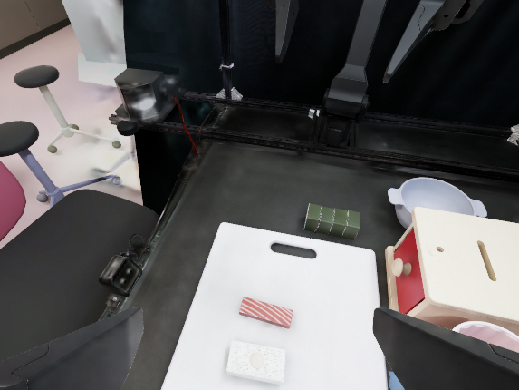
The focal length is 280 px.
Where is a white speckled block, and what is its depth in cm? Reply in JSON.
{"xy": [250, 356], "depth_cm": 34.9}
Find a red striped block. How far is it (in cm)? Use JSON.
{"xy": [265, 308], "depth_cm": 40.1}
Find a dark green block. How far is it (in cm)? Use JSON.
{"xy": [336, 225], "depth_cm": 47.6}
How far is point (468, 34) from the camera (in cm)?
56.3
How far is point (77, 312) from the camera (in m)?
0.638
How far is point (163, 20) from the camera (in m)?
0.781
